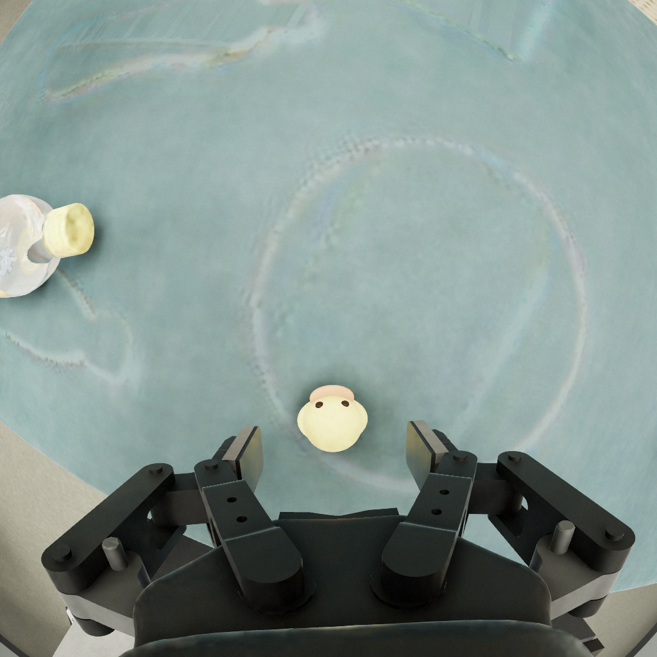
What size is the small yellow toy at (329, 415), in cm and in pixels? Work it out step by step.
True span ≈ 3.3 cm
Opposite edges: (310, 395), (355, 441)
Span in pixels = √((355 - 310)² + (441 - 395)²) = 64 px
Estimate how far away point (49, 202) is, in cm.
17.6
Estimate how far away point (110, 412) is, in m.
0.189
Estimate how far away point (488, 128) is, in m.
0.176
